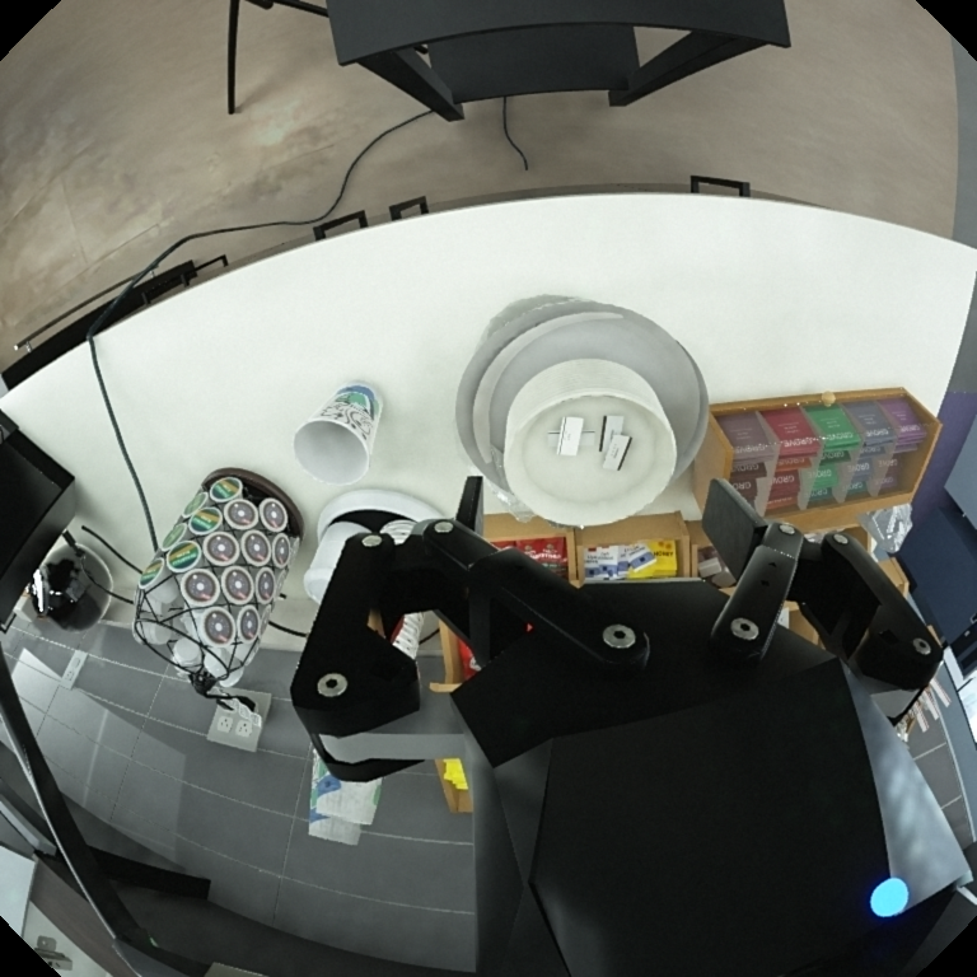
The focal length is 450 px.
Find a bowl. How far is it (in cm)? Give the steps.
Position in the image: (554, 486)
Endpoints: (505, 442), (675, 442)
Size in pixels = 675 − 505 = 170 px
Physical size ≈ 14.3 cm
Distance = focal length × physical size ÷ size in pixels = 450 × 14.3 ÷ 170 = 37.9 cm
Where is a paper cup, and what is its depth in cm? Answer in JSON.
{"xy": [345, 420], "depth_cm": 41.5}
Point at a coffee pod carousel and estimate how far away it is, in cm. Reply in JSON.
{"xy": [249, 513], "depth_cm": 55.0}
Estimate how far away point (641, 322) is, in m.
0.35
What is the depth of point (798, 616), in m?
0.51
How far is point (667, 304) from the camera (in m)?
0.42
